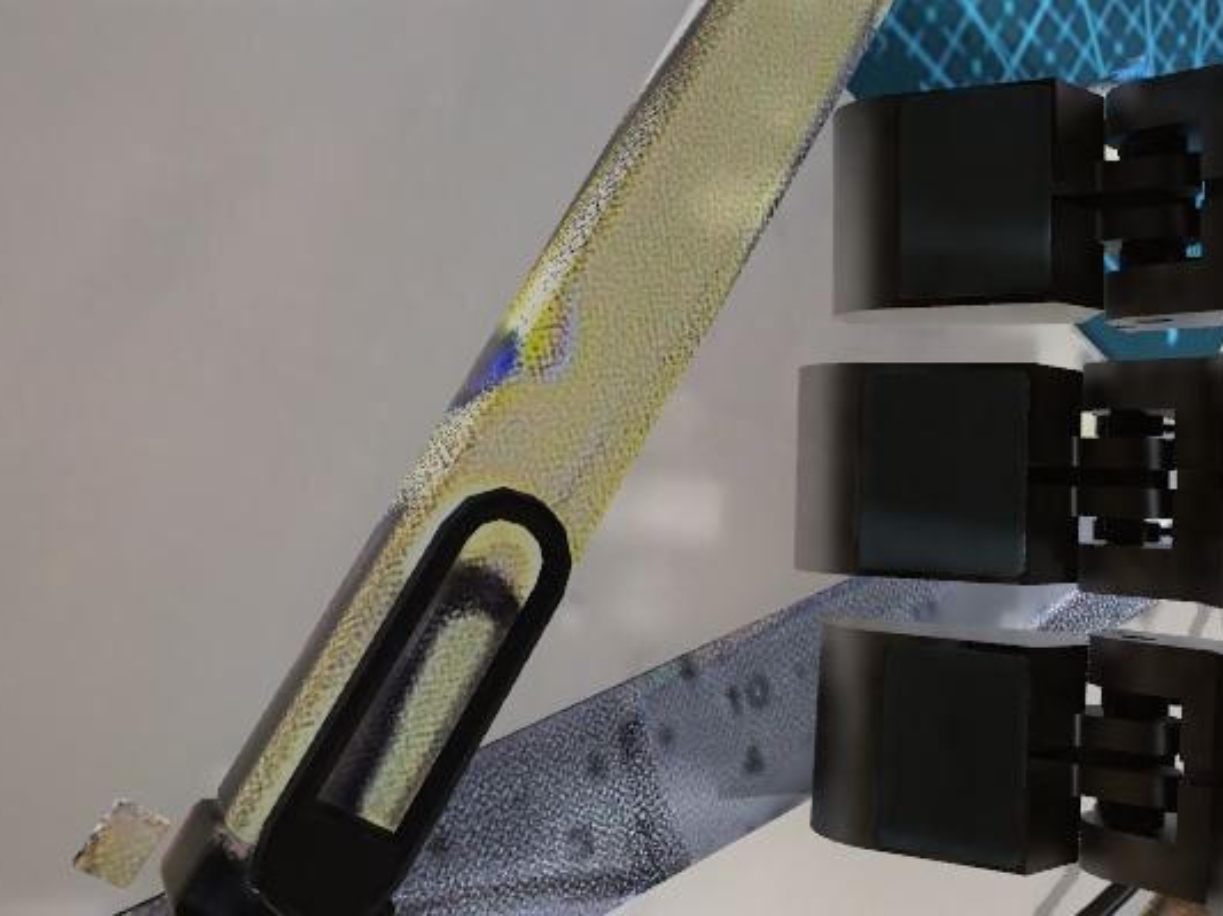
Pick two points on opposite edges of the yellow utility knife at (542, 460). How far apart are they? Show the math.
True span ≈ 1.9 cm
Edge pixels: (450, 403), (609, 502)
Span in the image = sqrt((609 - 450)^2 + (502 - 403)^2) = 187 px
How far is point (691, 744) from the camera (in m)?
0.138
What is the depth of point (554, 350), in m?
0.111
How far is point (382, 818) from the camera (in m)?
0.107
